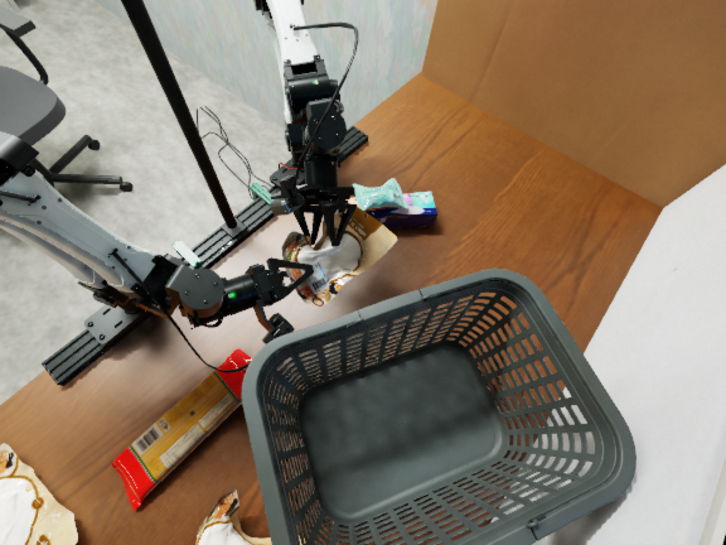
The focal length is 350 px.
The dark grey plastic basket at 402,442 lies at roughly 64.6 centimetres from the camera.
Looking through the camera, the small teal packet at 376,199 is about 79.0 centimetres away.
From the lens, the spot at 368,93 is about 142.4 centimetres away.
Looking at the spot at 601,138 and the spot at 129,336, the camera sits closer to the spot at 129,336.
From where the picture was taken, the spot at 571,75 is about 88.5 centimetres away.
